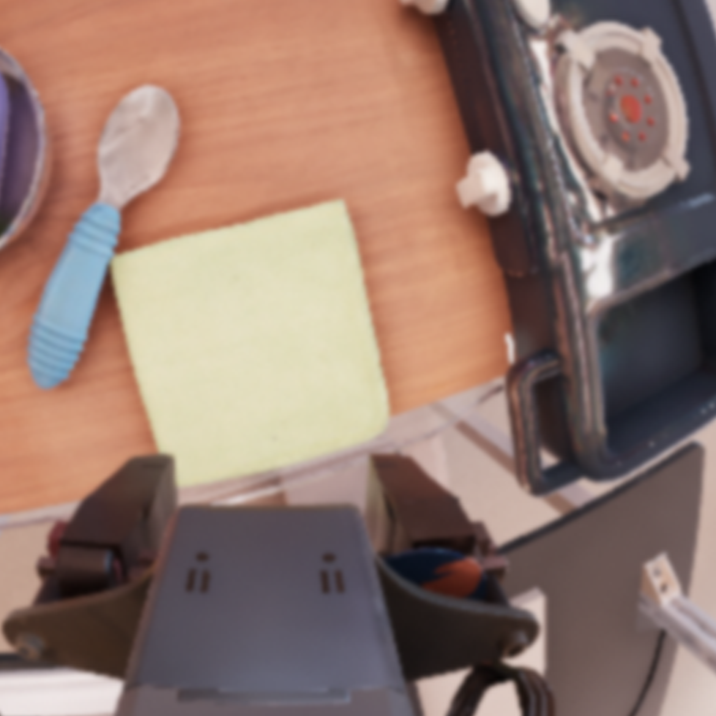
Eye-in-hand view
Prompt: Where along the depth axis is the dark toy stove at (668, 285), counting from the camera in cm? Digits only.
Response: 27

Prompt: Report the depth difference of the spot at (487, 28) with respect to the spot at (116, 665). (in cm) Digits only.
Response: 10

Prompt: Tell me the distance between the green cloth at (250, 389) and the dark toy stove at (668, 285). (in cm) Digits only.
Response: 23

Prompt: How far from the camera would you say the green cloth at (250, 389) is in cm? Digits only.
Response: 23

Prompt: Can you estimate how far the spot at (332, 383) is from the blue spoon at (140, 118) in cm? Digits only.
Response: 14

